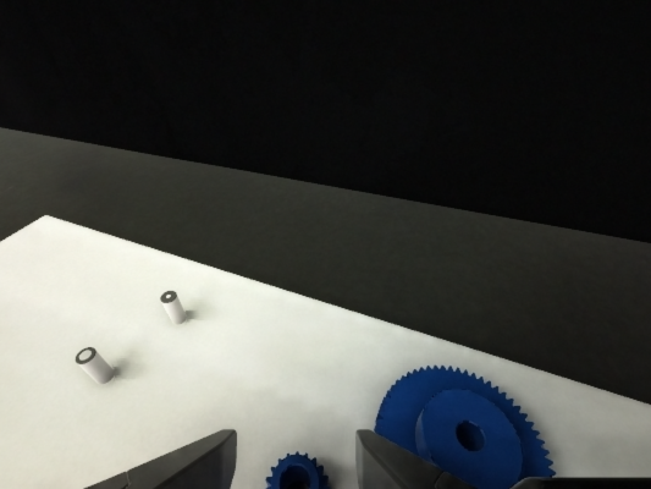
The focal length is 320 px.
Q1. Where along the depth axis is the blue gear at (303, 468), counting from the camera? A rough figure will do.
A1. 11 cm

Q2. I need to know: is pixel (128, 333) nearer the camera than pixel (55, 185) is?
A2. yep

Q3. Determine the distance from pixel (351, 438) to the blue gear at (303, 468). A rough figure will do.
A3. 3 cm

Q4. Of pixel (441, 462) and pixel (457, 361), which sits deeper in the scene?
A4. pixel (457, 361)

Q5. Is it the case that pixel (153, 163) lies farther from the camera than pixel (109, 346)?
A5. yep

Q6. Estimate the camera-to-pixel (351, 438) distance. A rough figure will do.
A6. 13 cm

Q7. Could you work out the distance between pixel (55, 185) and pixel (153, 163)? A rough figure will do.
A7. 8 cm

